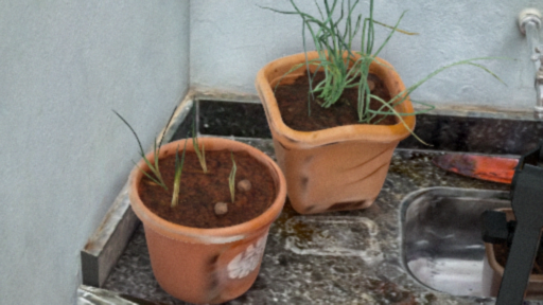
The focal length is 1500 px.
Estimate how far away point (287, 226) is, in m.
2.714
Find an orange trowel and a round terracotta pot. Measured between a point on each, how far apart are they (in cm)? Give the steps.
Orange trowel: at (498, 171), depth: about 286.5 cm
Round terracotta pot: at (180, 255), depth: about 245.2 cm
Gap in the image plane: about 59.8 cm
Depth gap = 286.5 - 245.2 = 41.3 cm
Distance = sqrt(gap in the image plane^2 + depth gap^2) = sqrt(59.8^2 + 41.3^2) = 72.7 cm
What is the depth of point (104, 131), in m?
2.491
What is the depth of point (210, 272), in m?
2.472
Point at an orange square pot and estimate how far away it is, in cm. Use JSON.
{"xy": [346, 153], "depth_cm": 262.3}
